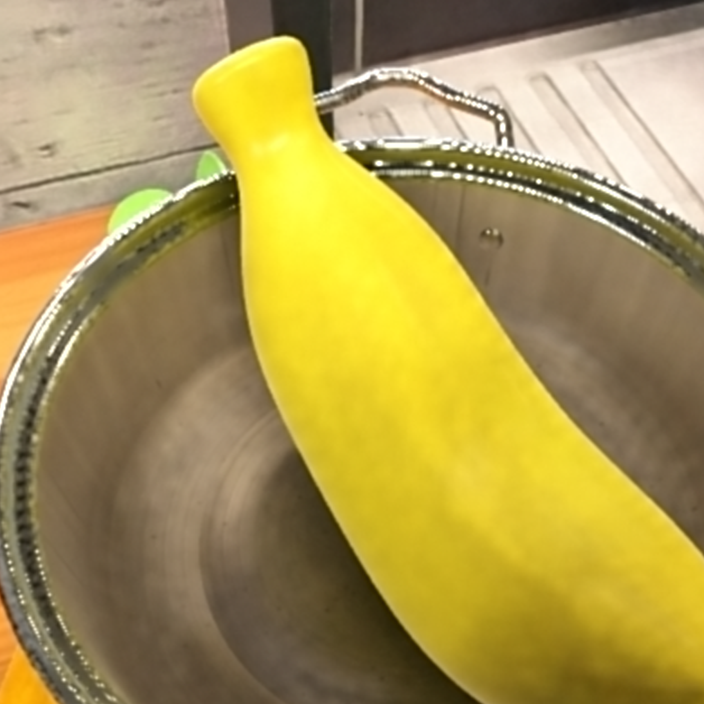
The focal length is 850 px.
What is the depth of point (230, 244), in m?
0.125
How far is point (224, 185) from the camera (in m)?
0.120
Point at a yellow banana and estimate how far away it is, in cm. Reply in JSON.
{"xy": [546, 580], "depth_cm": 8.1}
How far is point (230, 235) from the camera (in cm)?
12.4
